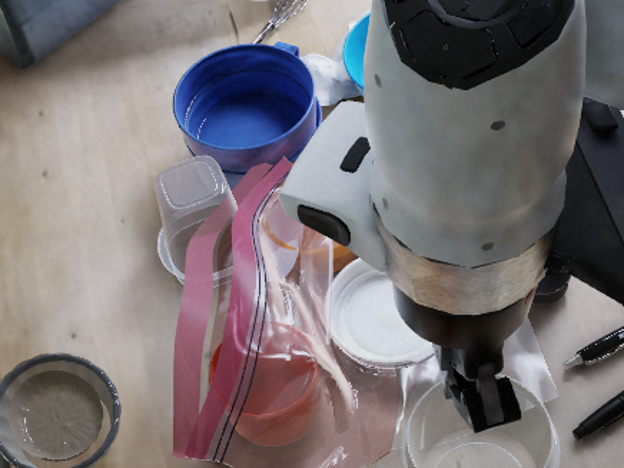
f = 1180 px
distance the small glass dish at (65, 421) to the dark blue cup at (235, 109): 28.2cm
more remote of the spot at (152, 43) and the small glass dish at (65, 421): the spot at (152, 43)
which nearer the spot at (241, 22) or the spot at (464, 275): the spot at (464, 275)
depth reading for the dark blue cup at (235, 109): 94.8cm
the spot at (278, 149) z-depth: 87.1cm
camera range to the spot at (25, 37): 102.9cm
closest to lens, the spot at (576, 171) or the spot at (138, 12): the spot at (576, 171)
